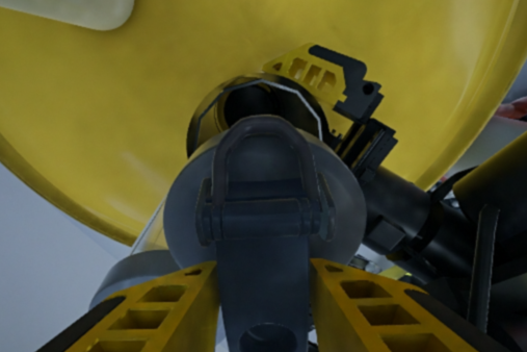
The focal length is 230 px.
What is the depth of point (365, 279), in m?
0.071
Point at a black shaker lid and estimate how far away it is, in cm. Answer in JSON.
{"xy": [289, 180], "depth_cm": 8.6}
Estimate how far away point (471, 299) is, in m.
0.108
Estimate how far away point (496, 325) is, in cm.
10.8
